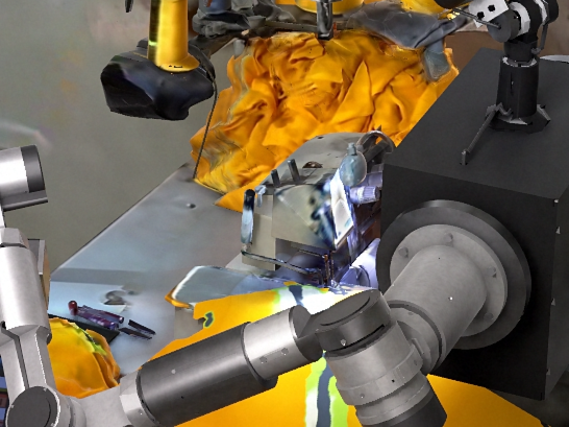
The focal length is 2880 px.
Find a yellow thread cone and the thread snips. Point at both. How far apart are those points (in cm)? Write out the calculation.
Yellow thread cone: at (170, 6), depth ≈ 356.2 cm
Thread snips: at (87, 312), depth ≈ 356.2 cm
Gap across the image ≈ 39.2 cm
Depth gap = 356.2 - 356.2 = 0.0 cm
Total distance = sqrt(gap across the image^2 + depth gap^2) = sqrt(39.2^2 + 0.0^2) = 39.2 cm
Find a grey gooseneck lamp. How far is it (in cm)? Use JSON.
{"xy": [348, 167], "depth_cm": 336.1}
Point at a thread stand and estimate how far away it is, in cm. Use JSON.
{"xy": [256, 15], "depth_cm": 376.4}
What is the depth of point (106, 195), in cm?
456.7
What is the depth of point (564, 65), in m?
3.008
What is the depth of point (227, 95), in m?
3.851
